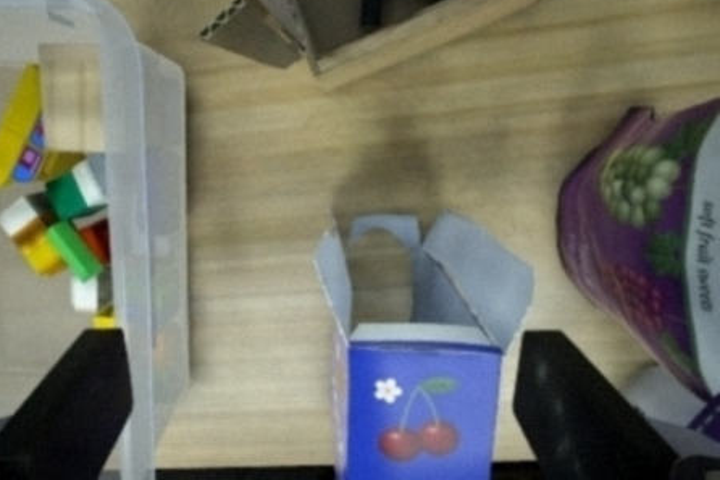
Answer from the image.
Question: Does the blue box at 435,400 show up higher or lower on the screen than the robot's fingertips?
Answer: lower

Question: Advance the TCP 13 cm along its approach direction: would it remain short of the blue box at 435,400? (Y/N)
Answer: N

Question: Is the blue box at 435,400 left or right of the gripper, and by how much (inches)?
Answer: right by 2.2

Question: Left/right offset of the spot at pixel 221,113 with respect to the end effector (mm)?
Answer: left by 70

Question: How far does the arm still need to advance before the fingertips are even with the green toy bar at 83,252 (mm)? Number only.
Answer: 235

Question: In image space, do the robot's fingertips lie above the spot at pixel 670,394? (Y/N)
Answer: Y

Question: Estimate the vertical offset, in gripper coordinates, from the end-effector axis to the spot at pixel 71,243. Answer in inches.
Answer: down by 2.4

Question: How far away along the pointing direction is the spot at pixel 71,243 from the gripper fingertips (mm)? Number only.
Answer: 236

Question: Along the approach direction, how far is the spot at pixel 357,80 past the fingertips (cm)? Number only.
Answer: 26.9

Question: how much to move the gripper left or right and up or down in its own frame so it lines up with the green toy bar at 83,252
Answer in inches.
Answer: left by 6.9 / down by 2.7

